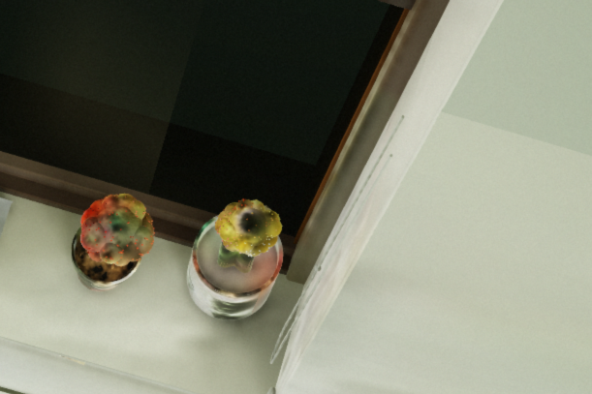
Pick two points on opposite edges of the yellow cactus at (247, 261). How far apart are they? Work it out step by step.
True size ~ 8.1 cm
Endpoints: (192, 248), (279, 269)
Size in the image = sqrt((279 - 192)**2 + (269 - 248)**2) = 89 px
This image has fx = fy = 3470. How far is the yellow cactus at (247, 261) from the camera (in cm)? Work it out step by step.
Distance = focal length * true size / size in the image = 3470 * 8.1 / 89 = 315.8 cm
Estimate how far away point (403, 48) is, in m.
2.536
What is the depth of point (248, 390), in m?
3.210
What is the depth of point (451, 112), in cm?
223.2
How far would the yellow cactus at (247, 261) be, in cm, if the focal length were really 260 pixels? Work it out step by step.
Distance = focal length * true size / size in the image = 260 * 8.1 / 89 = 23.7 cm
